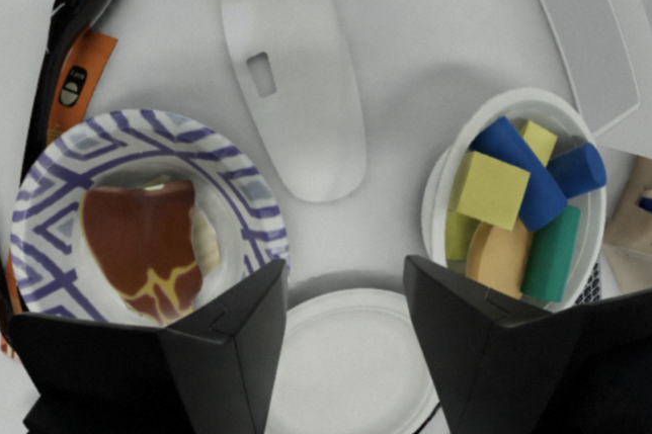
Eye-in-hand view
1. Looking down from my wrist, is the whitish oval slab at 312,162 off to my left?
Yes.
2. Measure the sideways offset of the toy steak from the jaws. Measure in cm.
Left 9.2 cm.
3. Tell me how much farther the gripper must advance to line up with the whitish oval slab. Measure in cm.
Approximately 9.9 cm.
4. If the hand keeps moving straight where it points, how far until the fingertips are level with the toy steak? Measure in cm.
Approximately 4.8 cm.
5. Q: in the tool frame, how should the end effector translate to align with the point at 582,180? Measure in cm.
Right 15.0 cm, up 1.7 cm.
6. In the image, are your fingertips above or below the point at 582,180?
Below.
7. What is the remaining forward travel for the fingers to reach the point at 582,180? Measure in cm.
Approximately 6.7 cm.
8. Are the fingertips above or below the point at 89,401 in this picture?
Above.
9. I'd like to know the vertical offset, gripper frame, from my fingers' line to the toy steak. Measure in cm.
Down 3.2 cm.
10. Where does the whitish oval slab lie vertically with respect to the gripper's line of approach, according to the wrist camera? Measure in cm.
Up 1.7 cm.
